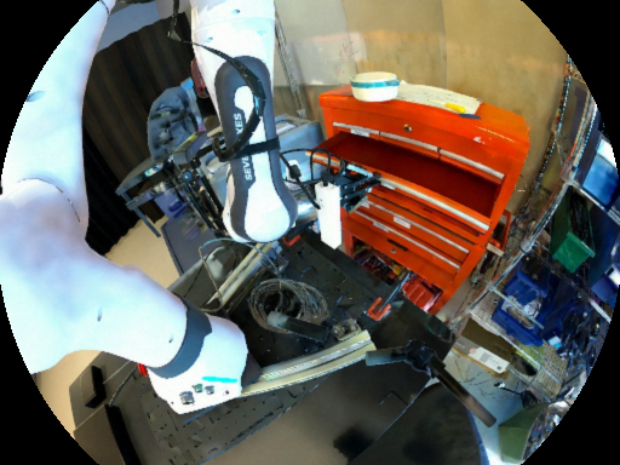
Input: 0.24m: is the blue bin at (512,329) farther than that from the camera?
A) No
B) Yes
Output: B)
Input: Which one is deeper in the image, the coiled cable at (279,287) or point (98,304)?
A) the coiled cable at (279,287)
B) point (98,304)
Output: A)
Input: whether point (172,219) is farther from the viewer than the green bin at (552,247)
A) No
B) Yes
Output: B)
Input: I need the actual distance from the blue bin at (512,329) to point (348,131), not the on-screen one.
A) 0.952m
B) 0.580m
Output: A)
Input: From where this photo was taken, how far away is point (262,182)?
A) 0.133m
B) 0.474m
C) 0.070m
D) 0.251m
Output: D)
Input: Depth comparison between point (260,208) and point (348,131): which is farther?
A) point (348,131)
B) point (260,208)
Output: A)
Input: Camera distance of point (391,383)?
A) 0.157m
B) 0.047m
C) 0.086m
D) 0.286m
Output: D)
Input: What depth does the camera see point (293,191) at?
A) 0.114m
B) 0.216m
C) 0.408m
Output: C)
